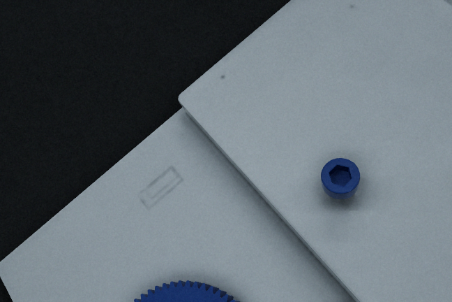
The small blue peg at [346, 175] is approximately 1.3cm in width.
